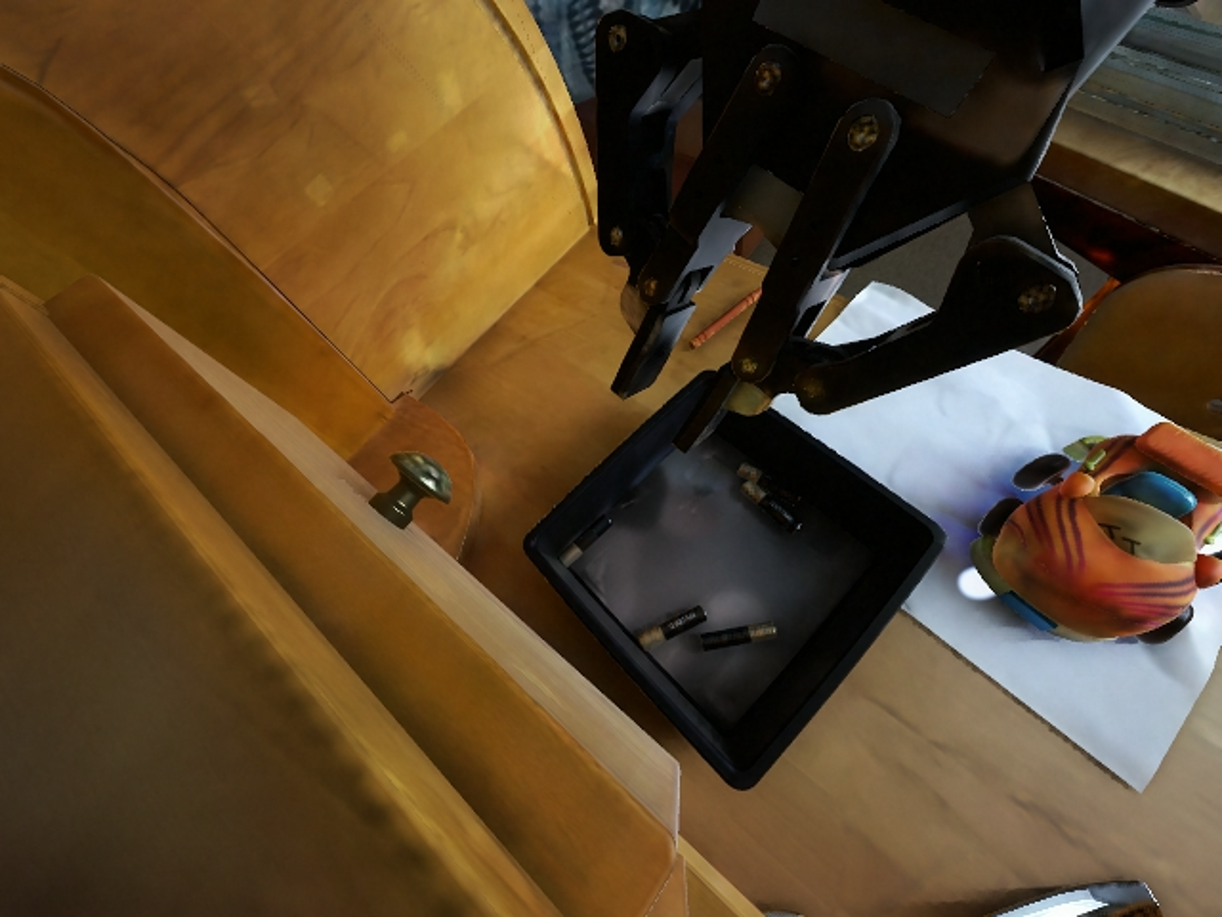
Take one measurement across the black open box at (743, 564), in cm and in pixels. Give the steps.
Physical size ≈ 17.2 cm
Endpoints: (622, 443), (851, 672)
Size in the image = √((851 − 622)² + (672 − 443)²) = 324 px
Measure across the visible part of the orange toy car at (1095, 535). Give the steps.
Physical size ≈ 12.1 cm
Endpoints: (1095, 435), (1095, 641)
Size in the image = 641 − 435 = 206 px
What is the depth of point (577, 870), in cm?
6.1
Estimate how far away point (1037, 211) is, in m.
0.094
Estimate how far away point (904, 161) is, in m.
0.099
